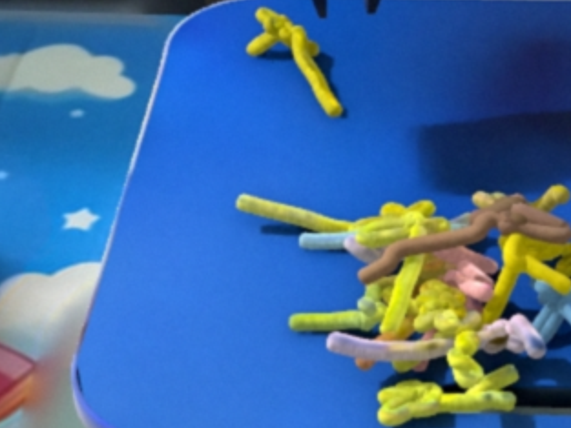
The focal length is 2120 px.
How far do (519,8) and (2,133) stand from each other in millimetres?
463

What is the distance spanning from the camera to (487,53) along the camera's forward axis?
3.752ft

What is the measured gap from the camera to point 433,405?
2.897 feet

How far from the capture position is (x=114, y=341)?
94.4cm

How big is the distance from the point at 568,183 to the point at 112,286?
231 millimetres

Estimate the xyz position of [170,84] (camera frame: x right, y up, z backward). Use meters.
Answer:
(-0.061, 0.069, -1.129)

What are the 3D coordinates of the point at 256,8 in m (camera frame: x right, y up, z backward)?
(-0.016, 0.116, -1.196)

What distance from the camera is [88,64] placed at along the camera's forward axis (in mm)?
1570

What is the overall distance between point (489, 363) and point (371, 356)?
6.1cm

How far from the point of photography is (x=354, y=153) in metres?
1.065

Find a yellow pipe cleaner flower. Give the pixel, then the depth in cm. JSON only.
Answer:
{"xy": [522, 254], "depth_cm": 92.5}

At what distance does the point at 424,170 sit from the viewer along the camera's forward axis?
1.050 m

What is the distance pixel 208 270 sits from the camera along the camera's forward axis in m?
0.986

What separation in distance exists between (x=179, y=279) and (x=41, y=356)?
1.146ft

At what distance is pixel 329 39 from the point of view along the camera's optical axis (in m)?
1.163
